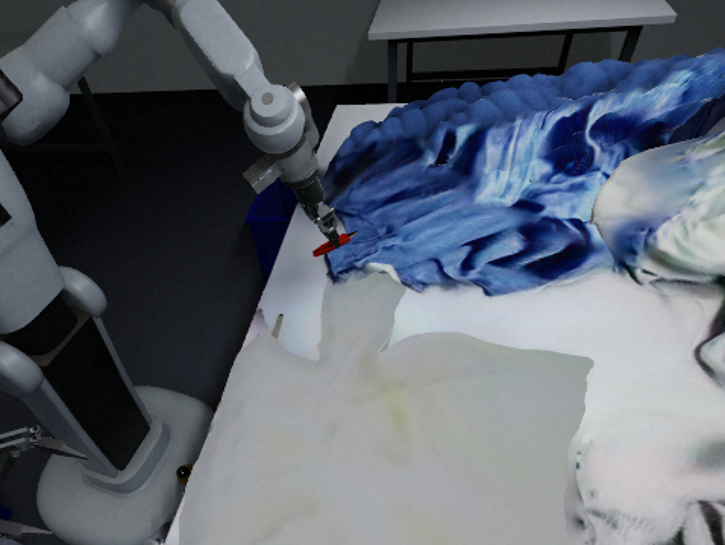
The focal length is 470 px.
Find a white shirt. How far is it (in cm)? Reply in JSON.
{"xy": [392, 529], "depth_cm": 64.9}
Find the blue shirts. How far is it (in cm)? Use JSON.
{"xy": [419, 129], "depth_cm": 130.7}
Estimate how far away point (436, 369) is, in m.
0.819
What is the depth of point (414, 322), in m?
0.934
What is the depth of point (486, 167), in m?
1.182
